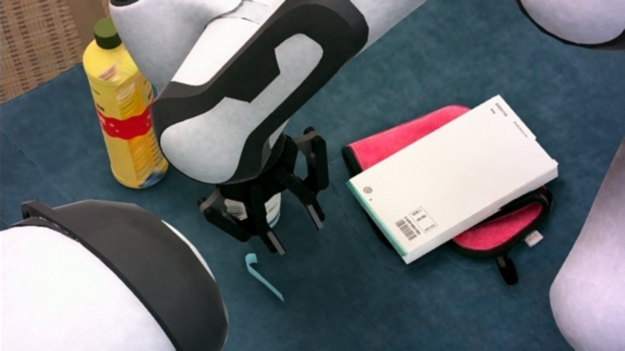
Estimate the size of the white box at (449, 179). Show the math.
True span ≈ 19.8 cm
Opposite edges: (375, 223), (531, 132)
Apparent span = √((531 − 375)² + (223 − 132)²) = 181 px
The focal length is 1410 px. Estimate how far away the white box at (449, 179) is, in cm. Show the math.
Distance = focal length × true span ÷ apparent span = 1410 × 19.8 ÷ 181 = 154.2 cm
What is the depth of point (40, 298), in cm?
62.1
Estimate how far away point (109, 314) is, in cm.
62.3
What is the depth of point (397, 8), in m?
0.95
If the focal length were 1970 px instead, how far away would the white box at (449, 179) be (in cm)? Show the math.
Distance = focal length × true span ÷ apparent span = 1970 × 19.8 ÷ 181 = 215.5 cm
